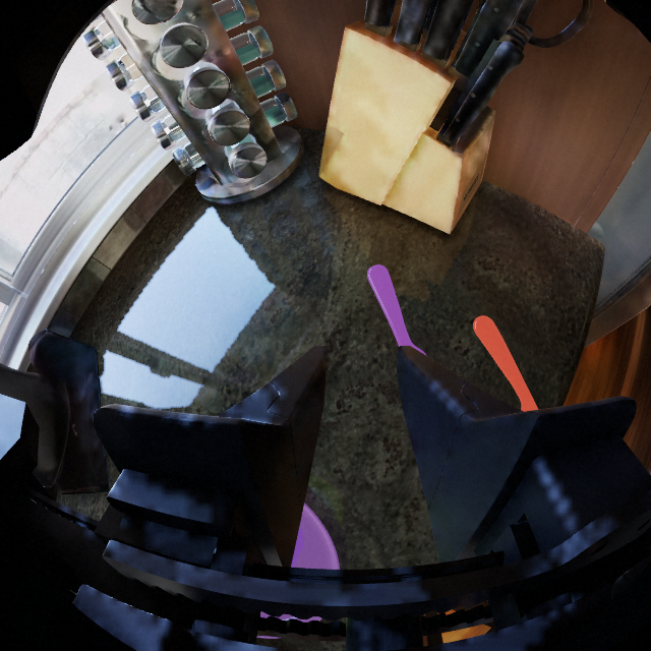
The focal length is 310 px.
[request] What is the distance between the black-handled knife at column 475, row 102 and the orange knife at column 482, row 329, measured point to point in centimeters?
[reply] Just about 19.9 cm.
[request] Estimate depth: the black-handled knife at column 475, row 102. [centimeters]
[reply] The depth is 15.9 cm.
[request] Compute the norm of the vector from the purple knife at column 385, row 293 to point column 141, row 113. [centimeters]
[reply] About 36.5 cm apart.
[request] How far from point column 177, row 58 is point column 245, row 529 in centimeters?
[reply] approx 34.1 cm
[request] In this image, is the purple knife at column 385, row 293 over 60 cm away from the camera?
[reply] No.
[request] For my depth test, please say which of the orange knife at column 482, row 329 and point column 514, row 474 is the farther object.
[reply] My answer is the orange knife at column 482, row 329.
[request] Estimate depth: point column 177, row 58. [centimeters]
[reply] It's roughly 18.8 cm from the lens.
